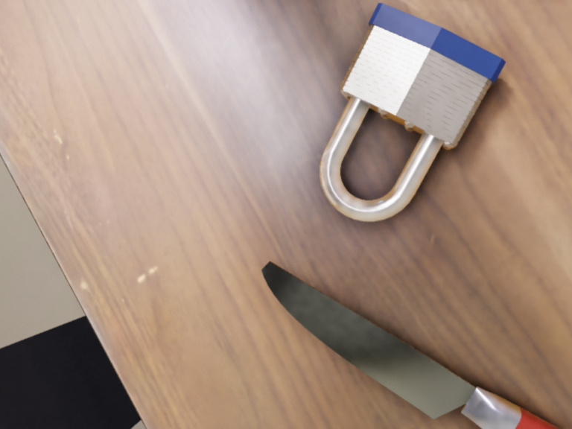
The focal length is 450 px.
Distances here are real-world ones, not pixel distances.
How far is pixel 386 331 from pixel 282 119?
4.25 inches

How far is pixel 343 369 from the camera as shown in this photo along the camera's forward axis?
0.207 m

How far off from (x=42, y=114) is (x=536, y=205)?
0.803 ft

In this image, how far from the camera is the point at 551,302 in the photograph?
0.182 m

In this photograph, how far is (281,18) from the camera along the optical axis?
207 mm

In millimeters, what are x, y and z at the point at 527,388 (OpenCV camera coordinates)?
(105, 76, 187)

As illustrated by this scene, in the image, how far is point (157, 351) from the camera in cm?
23.2

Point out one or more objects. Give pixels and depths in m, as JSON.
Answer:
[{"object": "knife", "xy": [413, 382], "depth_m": 0.194}]

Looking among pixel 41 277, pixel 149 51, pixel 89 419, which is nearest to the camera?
pixel 149 51

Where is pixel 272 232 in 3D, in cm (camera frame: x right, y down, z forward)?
(-0.6, 0.9, 21.3)

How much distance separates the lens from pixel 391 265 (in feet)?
0.654

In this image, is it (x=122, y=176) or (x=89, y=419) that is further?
(x=89, y=419)

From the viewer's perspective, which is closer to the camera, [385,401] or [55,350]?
[385,401]

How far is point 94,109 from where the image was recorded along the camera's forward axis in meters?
0.234

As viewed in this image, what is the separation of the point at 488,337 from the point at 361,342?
55mm

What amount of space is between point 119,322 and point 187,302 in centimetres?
4.0

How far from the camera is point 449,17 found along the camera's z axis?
0.188 m

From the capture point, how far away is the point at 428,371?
19.2cm
